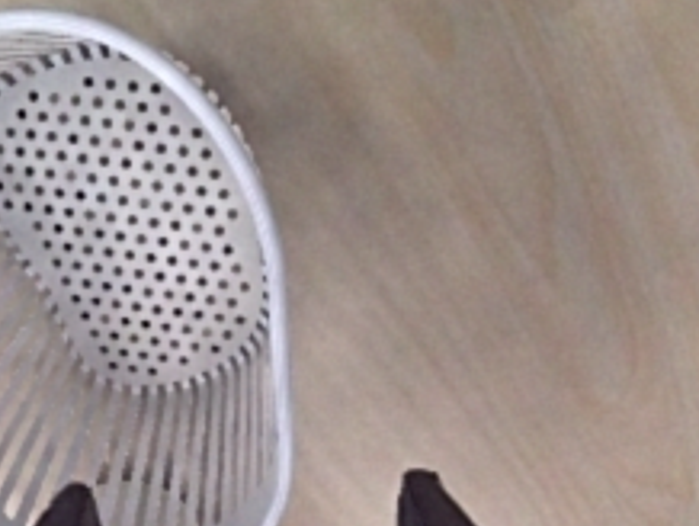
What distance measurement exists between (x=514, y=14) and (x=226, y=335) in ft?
0.468

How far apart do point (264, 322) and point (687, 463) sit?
0.693 ft

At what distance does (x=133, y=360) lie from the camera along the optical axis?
0.223 meters

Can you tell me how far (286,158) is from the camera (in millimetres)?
208

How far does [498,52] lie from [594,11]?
3.8cm

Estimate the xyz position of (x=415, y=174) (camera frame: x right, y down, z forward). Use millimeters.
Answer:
(21, -28, 215)

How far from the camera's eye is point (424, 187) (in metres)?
0.217

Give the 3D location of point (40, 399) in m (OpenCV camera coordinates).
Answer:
(-0.113, 0.051, 0.227)

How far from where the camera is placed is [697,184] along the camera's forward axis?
231 mm

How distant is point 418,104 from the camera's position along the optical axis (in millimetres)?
207

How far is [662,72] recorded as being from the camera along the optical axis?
8.41 inches

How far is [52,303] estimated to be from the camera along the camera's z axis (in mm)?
212

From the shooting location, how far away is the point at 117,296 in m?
0.213

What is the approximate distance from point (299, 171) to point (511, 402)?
122 mm

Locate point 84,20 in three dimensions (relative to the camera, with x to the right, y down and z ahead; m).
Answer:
(-0.043, -0.040, 0.100)

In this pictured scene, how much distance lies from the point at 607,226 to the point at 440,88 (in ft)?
0.263

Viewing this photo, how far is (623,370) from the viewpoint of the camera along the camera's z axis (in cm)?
25.6
